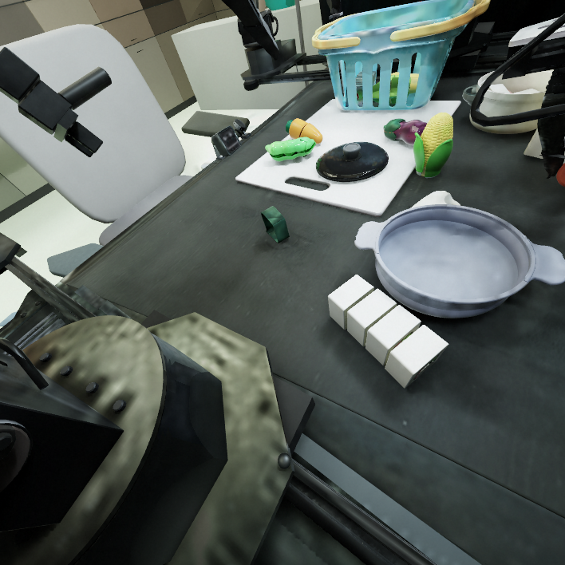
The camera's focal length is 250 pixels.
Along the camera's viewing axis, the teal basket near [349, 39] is 428 mm out.
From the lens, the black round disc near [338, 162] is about 405 mm away.
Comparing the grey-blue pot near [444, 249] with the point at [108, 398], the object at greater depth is the grey-blue pot near [444, 249].
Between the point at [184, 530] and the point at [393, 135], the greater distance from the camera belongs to the point at [393, 135].
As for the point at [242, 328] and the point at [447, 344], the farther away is the point at [242, 328].
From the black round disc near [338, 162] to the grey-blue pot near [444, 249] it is 228 mm.
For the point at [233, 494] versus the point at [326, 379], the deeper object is the point at [326, 379].
